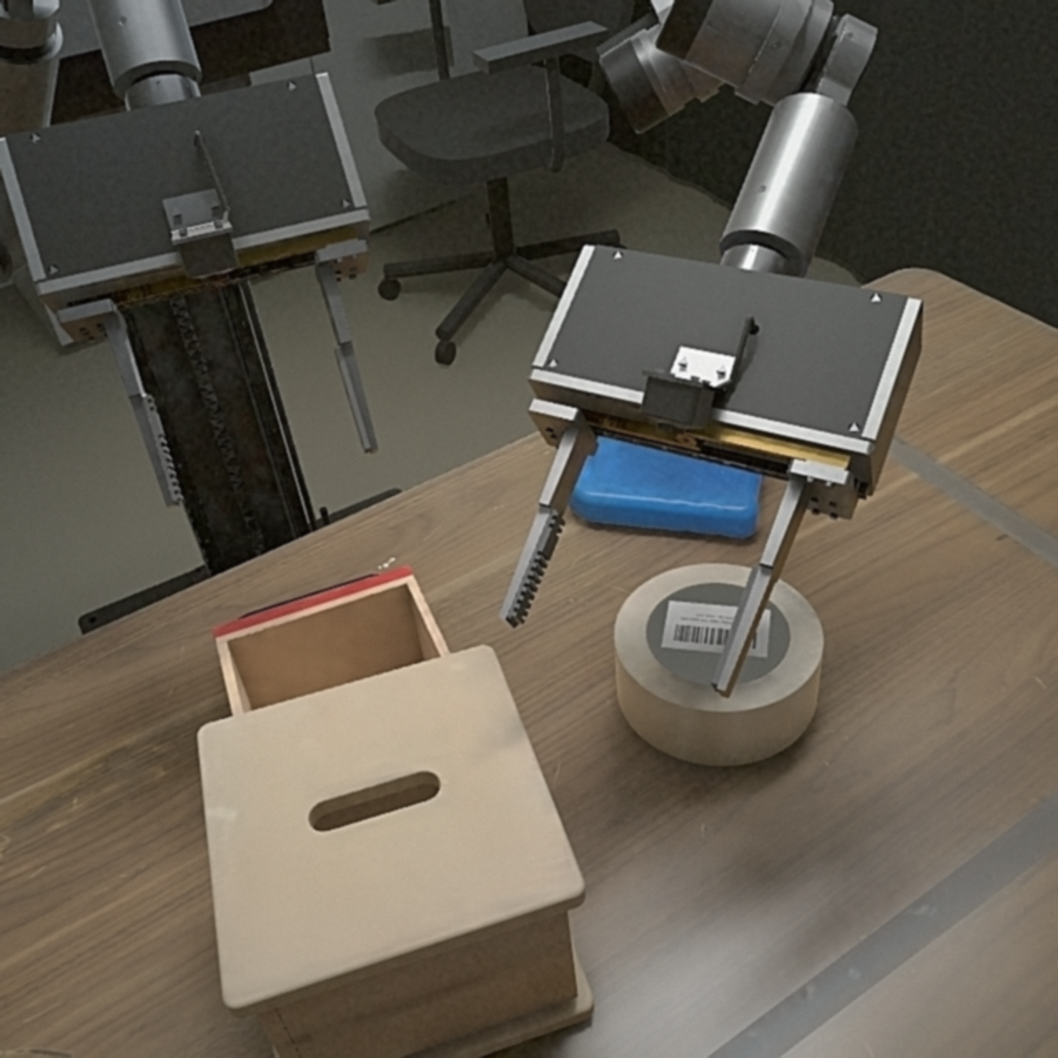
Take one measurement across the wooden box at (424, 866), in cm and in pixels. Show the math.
Real span ~ 15.0 cm
Opposite edges: (215, 926), (563, 827)
Span in pixels = sqrt((563 - 215)**2 + (926 - 827)**2) = 362 px
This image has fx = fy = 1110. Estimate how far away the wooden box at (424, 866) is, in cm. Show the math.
Depth = focal length * real span / span in pixels = 1110 * 15.0 / 362 = 46.0 cm
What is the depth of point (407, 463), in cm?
231.3
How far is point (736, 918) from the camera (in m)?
0.559
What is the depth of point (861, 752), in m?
0.627
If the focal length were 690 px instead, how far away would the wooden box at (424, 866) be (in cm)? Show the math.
Depth = focal length * real span / span in pixels = 690 * 15.0 / 362 = 28.6 cm
